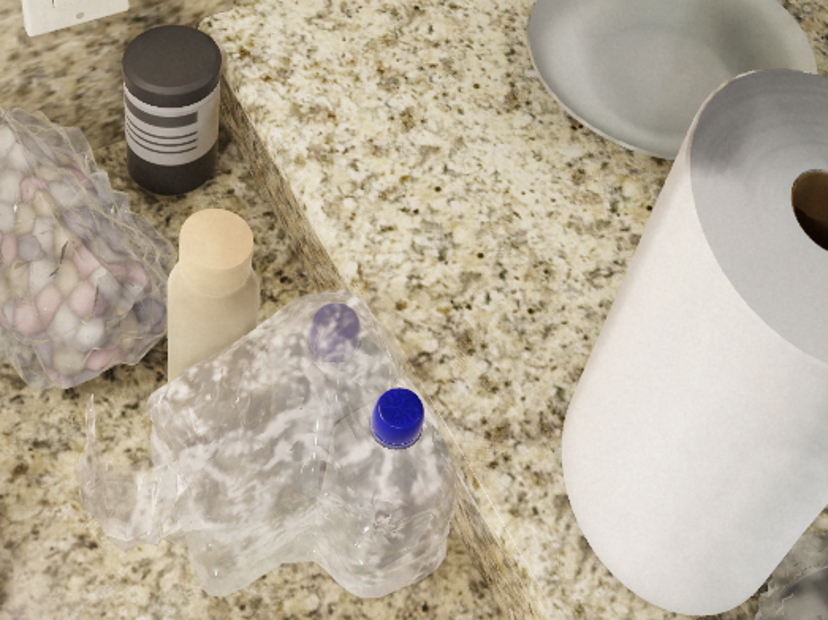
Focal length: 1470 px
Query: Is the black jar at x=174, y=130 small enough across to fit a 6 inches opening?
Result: Yes
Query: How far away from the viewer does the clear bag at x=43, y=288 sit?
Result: 36.8 inches
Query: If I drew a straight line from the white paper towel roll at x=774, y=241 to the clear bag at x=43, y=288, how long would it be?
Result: 19.4 inches
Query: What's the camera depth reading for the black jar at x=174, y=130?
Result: 41.6 inches
